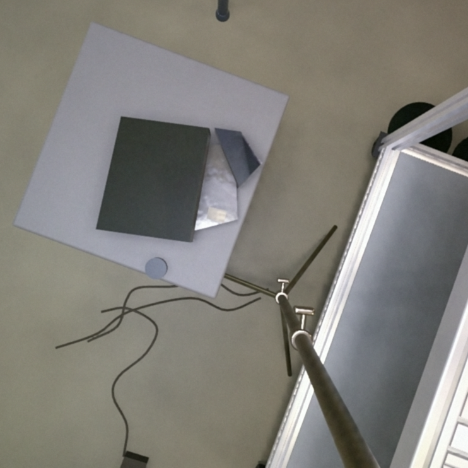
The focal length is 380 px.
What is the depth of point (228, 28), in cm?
116.3
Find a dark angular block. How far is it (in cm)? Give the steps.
Pixel: (240, 161)
Opposite edges: (225, 158), (251, 147)
Size in the image = √((251 − 225)² + (158 − 147)²) = 28 px
Real size ≈ 5.6 cm
Depth = focal length × real size / size in the image = 380 × 5.6 / 28 = 76.0 cm
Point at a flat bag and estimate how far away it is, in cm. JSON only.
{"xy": [224, 193], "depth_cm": 78.0}
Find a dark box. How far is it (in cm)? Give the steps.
Pixel: (150, 163)
Opposite edges: (144, 235), (163, 121)
Size in the image = √((163 − 144)² + (235 − 121)²) = 116 px
Real size ≈ 22.6 cm
Depth = focal length × real size / size in the image = 380 × 22.6 / 116 = 74.0 cm
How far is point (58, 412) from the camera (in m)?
1.116
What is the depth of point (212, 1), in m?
1.164
